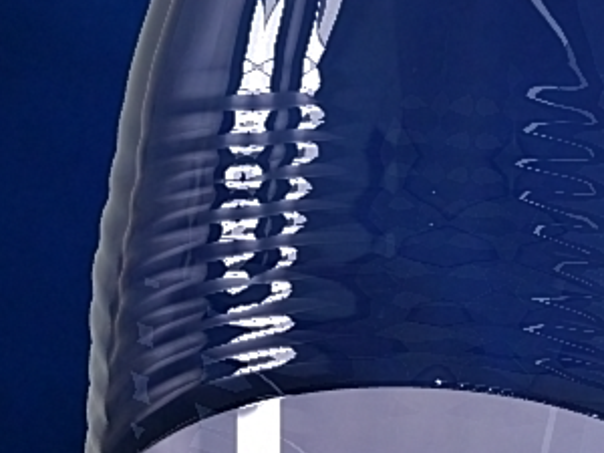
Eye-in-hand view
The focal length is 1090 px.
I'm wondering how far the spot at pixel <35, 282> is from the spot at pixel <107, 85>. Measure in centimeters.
2.5 cm or so.
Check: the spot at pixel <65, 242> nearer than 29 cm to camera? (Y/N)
Y
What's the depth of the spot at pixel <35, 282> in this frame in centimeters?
Depth: 13.2 cm.
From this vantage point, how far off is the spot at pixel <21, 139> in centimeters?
12.8 cm, roughly.
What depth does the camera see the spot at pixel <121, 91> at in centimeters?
12.6 cm from the camera.
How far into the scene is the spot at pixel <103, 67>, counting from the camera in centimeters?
Maybe 12.5 cm.
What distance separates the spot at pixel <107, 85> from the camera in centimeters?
Maybe 12.6 cm.
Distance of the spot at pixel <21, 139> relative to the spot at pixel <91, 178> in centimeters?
Just about 0.9 cm.
